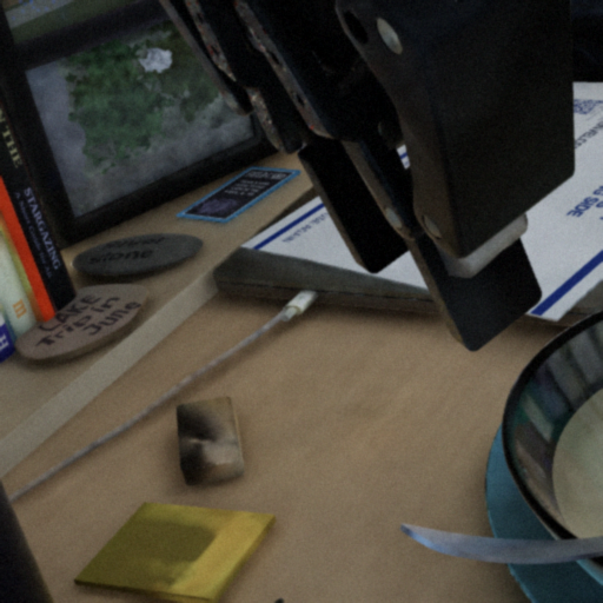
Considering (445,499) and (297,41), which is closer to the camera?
(297,41)

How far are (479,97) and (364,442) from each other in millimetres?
363

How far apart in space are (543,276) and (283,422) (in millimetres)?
164

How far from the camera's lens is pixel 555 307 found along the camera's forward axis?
540 mm

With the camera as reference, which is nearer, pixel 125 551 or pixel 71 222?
pixel 125 551

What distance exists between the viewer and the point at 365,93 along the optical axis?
19.1 cm

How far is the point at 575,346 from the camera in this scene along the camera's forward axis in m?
0.417

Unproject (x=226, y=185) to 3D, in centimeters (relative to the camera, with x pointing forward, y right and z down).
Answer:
(80.0, -5.7, -8.9)

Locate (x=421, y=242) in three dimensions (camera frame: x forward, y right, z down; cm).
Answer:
(21.2, 2.4, -1.2)

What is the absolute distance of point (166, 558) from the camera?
1.487ft

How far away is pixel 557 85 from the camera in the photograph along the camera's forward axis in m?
0.166

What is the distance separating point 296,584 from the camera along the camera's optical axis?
428 millimetres

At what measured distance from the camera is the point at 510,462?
351mm

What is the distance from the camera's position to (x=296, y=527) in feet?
1.510

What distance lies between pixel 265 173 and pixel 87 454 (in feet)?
1.057

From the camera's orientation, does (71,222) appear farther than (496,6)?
Yes

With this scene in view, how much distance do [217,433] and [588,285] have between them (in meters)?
0.209

